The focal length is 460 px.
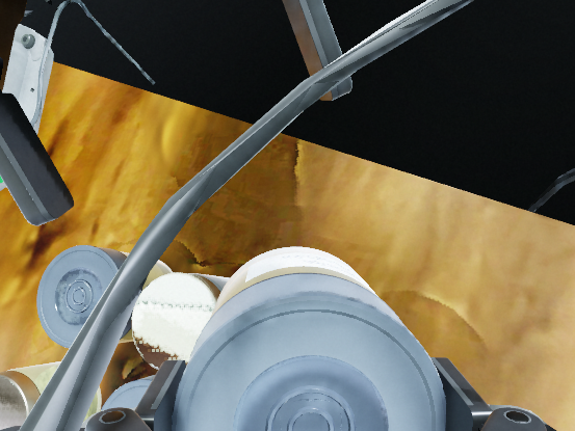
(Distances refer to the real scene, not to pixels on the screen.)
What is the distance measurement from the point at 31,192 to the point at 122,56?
4.594 ft

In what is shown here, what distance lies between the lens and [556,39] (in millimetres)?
1018

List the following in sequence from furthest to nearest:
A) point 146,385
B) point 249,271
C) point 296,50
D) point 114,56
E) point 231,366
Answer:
point 114,56 > point 296,50 > point 146,385 > point 249,271 > point 231,366

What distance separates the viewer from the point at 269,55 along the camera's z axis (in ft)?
4.024

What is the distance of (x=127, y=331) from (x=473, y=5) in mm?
1083

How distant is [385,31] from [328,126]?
1.078m

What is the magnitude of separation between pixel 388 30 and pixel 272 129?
31 mm

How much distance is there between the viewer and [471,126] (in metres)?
1.050

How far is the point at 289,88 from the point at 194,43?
0.328m

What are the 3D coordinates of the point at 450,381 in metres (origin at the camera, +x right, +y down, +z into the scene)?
(0.046, 0.047, 0.129)

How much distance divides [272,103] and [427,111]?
0.391m

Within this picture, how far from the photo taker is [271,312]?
12.6 cm

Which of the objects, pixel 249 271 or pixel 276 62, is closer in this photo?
pixel 249 271

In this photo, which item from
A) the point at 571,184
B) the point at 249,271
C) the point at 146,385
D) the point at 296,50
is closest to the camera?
the point at 249,271

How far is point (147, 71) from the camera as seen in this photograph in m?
1.342

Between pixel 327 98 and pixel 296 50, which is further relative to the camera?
pixel 296 50

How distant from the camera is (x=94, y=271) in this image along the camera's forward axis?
0.351 m

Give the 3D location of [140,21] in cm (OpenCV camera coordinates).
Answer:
(-43.6, -57.7, 137.0)

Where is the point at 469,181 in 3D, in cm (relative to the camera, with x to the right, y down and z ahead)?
(41.0, -7.7, 103.7)

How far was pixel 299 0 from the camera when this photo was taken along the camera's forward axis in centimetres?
12.5

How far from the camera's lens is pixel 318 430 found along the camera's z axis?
131mm

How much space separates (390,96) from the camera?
111.5cm

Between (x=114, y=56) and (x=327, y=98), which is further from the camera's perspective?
(x=114, y=56)
